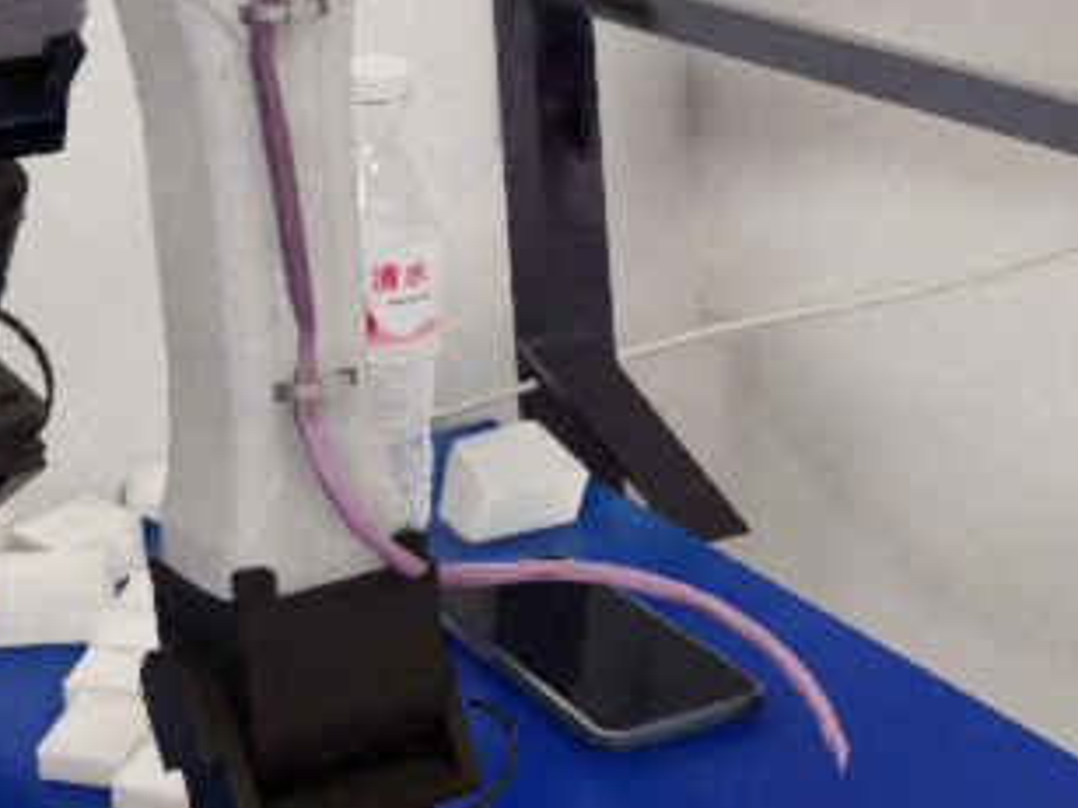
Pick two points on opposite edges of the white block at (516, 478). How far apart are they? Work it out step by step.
Real span: about 6.9 cm
Edge pixels: (441, 495), (580, 464)
Span in the image = sqrt((580 - 441)^2 + (495 - 464)^2) = 142 px
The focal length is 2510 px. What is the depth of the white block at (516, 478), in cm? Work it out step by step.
Depth = focal length * real span / span in the image = 2510 * 6.9 / 142 = 122.0 cm
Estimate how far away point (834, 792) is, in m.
1.007
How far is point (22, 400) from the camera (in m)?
1.005
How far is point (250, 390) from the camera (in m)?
0.707
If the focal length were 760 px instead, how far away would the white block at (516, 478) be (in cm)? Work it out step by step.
Depth = focal length * real span / span in the image = 760 * 6.9 / 142 = 36.9 cm
